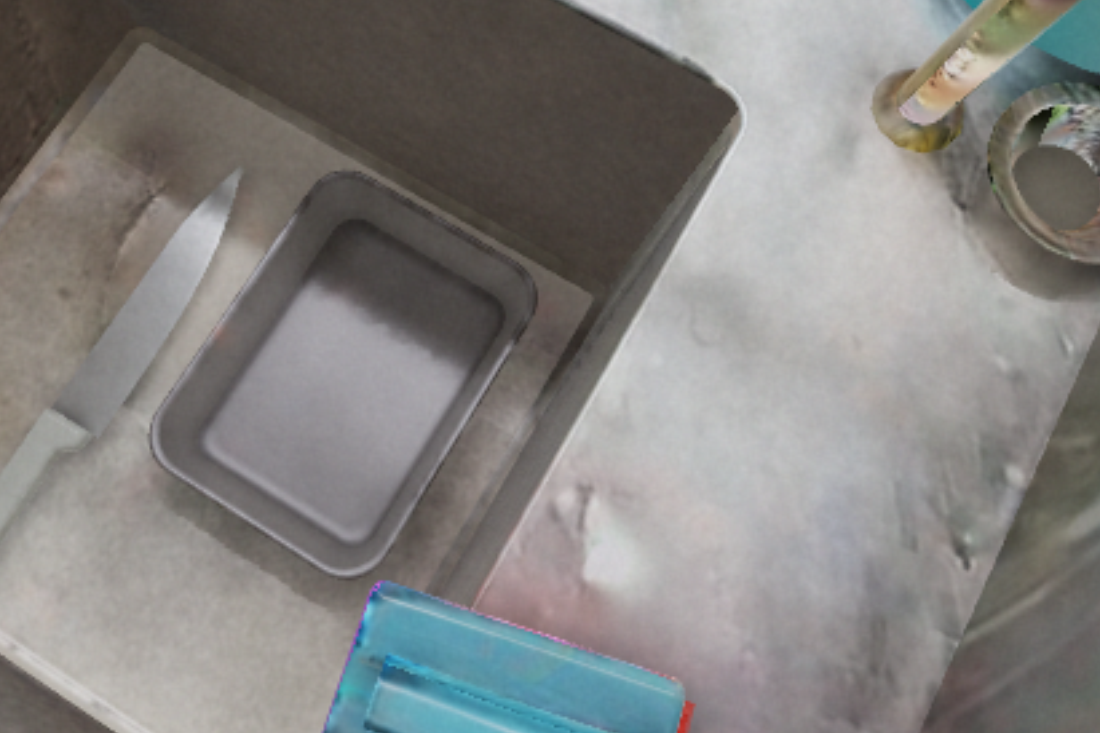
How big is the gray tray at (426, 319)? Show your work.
True size: about 24.7 cm
Edges: (246, 523), (441, 217)
Size in the image = sqrt((441 - 246)^2 + (523 - 217)^2) = 363 px
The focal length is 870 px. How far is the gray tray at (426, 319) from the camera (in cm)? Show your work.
Distance = focal length * true size / size in the image = 870 * 24.7 / 363 = 59.2 cm
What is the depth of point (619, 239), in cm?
56.5
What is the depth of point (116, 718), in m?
0.589
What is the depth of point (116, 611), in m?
0.606
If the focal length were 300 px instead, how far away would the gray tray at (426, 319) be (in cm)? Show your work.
Distance = focal length * true size / size in the image = 300 * 24.7 / 363 = 20.4 cm
